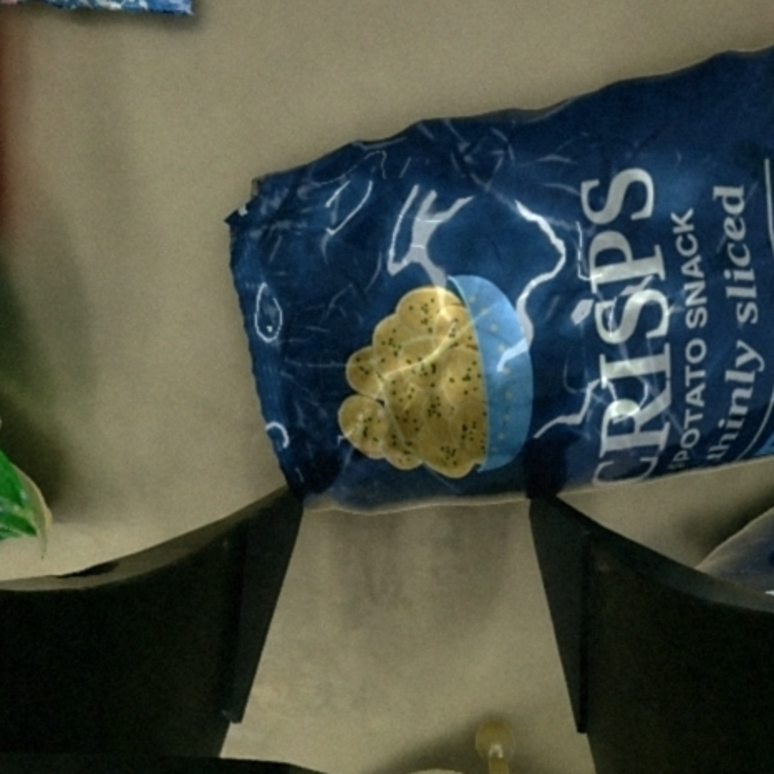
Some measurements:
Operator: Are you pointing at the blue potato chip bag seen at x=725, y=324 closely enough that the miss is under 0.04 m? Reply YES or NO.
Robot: NO.
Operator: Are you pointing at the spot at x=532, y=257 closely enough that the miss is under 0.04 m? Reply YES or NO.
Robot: NO.
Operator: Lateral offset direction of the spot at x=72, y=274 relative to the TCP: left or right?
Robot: left
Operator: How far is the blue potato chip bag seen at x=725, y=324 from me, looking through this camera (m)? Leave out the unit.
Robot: 0.099
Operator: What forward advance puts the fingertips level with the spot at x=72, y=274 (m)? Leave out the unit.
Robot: 0.032
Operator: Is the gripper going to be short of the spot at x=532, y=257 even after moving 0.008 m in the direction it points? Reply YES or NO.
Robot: YES.
